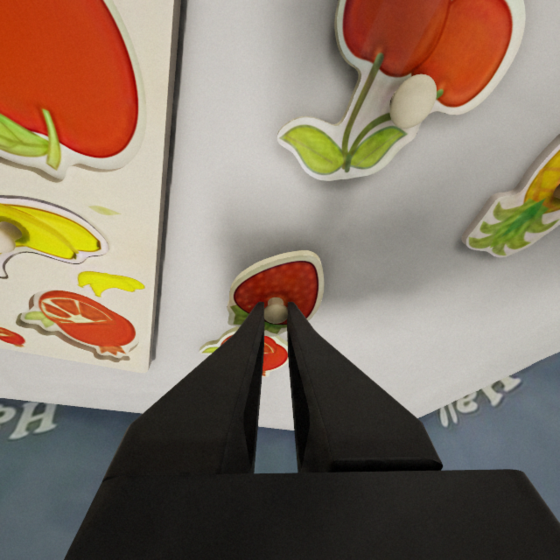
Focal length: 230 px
Prompt: Is point (234, 95) or point (303, 199) the nearer one?
Response: point (234, 95)

Prompt: Depth to point (332, 465), please. Report lengths in centimeters.
Response: 3.9 centimetres

Prompt: What is the Euclidean distance between point (369, 18) and point (272, 35) (centimeters)?
Response: 2.7 centimetres

Prompt: Which of point (369, 18) and point (253, 392) is the camera farther from?
Response: point (253, 392)

Prompt: What depth does the camera see point (51, 51) at (centimeters)?
Response: 6.8 centimetres

Prompt: Check whether the distance from the camera to point (272, 35) exceeds 3 centimetres.
Response: yep

